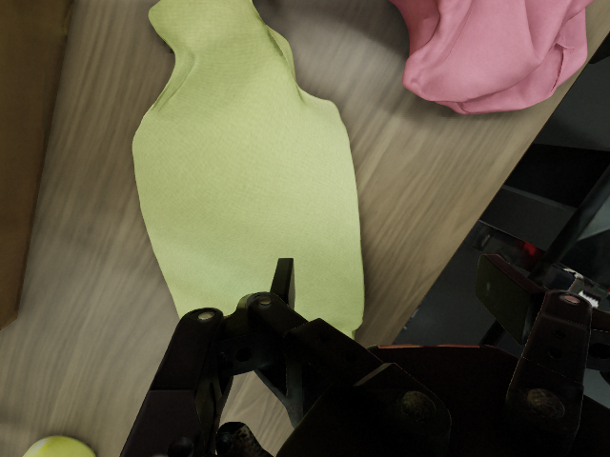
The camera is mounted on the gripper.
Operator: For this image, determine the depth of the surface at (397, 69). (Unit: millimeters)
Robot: 258 mm.
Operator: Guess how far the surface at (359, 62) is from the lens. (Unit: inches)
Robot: 10.1 in.
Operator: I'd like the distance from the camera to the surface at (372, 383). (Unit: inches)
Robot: 2.8 in.
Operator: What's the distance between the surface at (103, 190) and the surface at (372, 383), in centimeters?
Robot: 29.2 cm.
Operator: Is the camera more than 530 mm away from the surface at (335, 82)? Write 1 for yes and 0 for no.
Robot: 0
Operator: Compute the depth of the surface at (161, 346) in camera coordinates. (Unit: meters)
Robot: 0.337 m.
